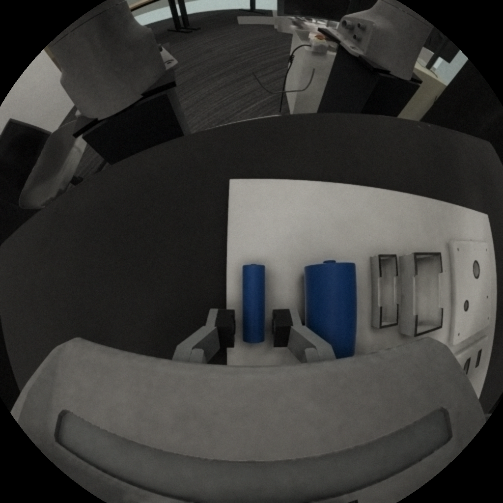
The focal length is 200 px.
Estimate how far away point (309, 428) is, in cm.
4.2
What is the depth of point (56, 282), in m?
0.144
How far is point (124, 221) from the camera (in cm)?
15.4
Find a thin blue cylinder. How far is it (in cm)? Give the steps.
Location: (257, 272)
Edge pixels: (253, 264), (253, 343)
Size in the image = 343 - 264 = 79 px
True size: about 5.0 cm
Depth = focal length * true size / size in the image = 200 * 5.0 / 79 = 12.7 cm
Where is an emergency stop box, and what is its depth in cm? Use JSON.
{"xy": [319, 42], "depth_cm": 47.7}
